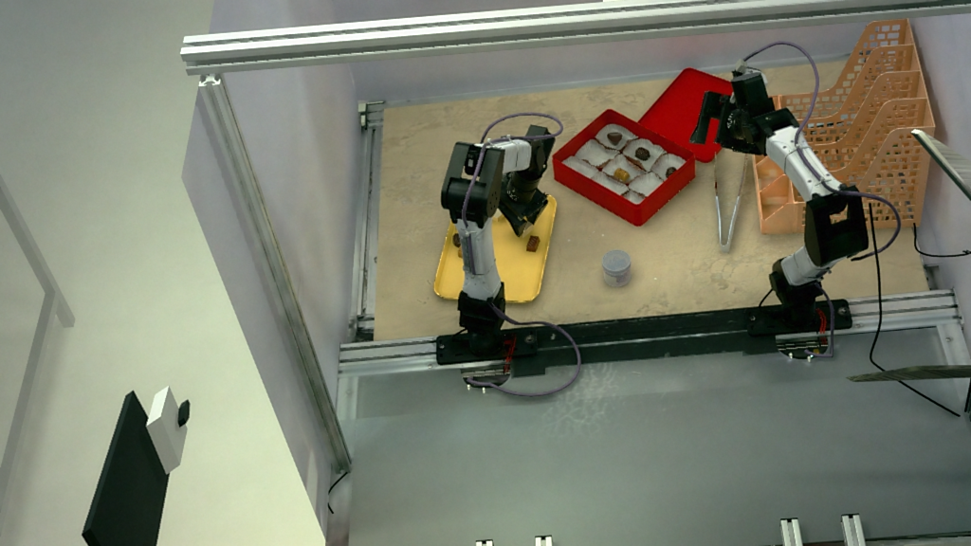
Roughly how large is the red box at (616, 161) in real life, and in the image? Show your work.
Actual span ≈ 26.4 cm
Edge pixels: (573, 137), (675, 195)
Apparent span = √((675 - 573)² + (195 - 137)²) = 117 px
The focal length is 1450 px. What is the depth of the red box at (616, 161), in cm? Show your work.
Distance from the camera = focal length × actual span / apparent span = 1450 × 26.4 / 117 = 327.2 cm
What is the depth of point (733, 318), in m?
2.836
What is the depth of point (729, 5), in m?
1.922
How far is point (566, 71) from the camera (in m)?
3.364
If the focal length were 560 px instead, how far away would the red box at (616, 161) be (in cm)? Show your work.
Distance from the camera = focal length × actual span / apparent span = 560 × 26.4 / 117 = 126.4 cm
